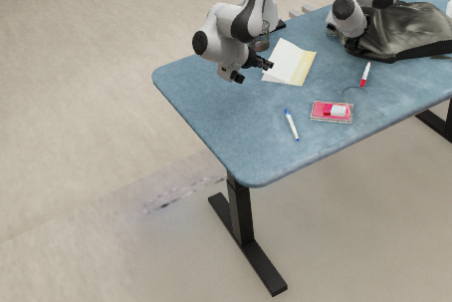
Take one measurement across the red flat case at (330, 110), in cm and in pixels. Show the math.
Actual size: about 12.7 cm
Endpoints: (311, 109), (352, 113)
Size in the image = sqrt((352 - 311)^2 + (113 - 109)^2) = 41 px
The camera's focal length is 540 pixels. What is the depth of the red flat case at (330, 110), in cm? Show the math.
Depth = focal length * actual size / size in the image = 540 * 12.7 / 41 = 167.3 cm
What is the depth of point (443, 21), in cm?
196.5
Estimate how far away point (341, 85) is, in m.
1.836
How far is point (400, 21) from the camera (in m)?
1.990
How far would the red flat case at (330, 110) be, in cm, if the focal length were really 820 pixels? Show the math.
Depth = focal length * actual size / size in the image = 820 * 12.7 / 41 = 254.0 cm
